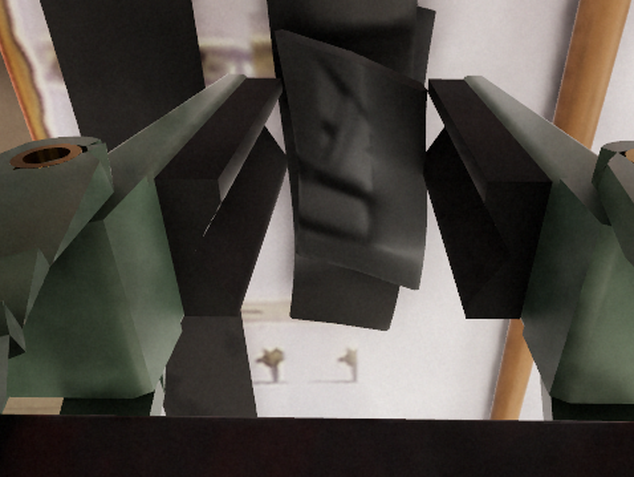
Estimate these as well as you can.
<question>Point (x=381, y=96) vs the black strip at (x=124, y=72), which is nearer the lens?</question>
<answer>Point (x=381, y=96)</answer>
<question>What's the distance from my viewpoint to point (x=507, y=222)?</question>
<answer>53 mm</answer>
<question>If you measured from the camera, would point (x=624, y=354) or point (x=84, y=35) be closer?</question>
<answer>Point (x=624, y=354)</answer>
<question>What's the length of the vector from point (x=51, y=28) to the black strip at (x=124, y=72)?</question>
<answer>19 mm</answer>
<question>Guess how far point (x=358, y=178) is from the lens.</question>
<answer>111 mm</answer>
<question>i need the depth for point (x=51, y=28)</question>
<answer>112 mm</answer>
